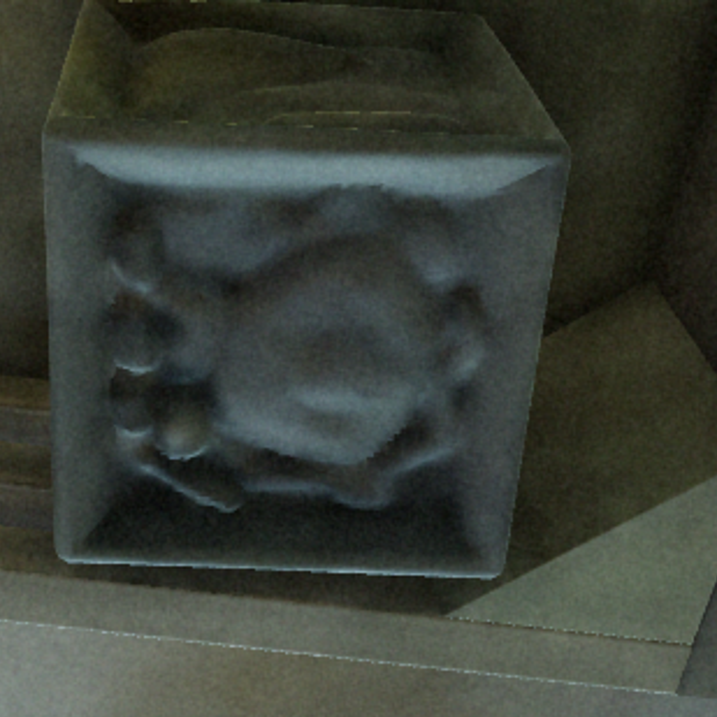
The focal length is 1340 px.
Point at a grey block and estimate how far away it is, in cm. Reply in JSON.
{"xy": [244, 193], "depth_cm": 14.3}
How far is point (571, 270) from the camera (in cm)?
20.0
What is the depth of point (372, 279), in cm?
14.4
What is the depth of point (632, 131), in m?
0.190
